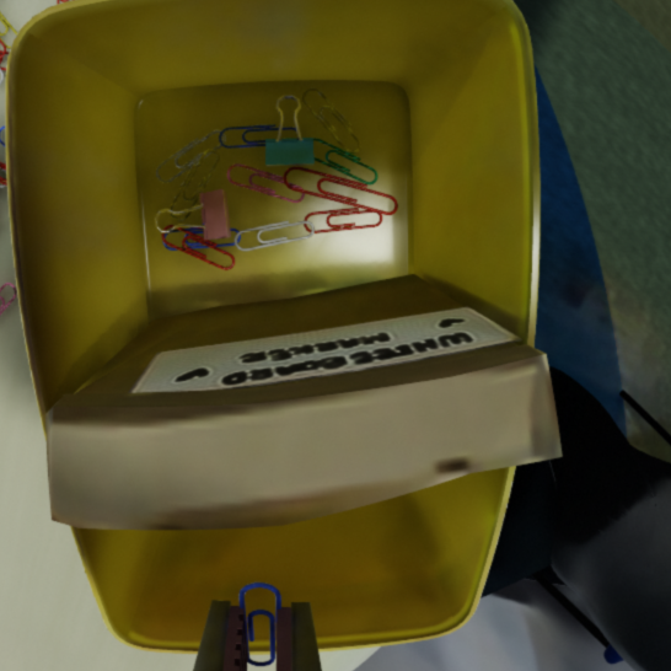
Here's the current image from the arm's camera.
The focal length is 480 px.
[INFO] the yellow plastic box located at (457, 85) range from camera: 5 inches
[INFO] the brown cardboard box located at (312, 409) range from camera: 4 inches
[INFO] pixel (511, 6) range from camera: 4 inches
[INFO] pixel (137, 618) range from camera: 6 inches
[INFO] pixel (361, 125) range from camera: 7 inches
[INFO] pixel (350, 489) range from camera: 4 inches
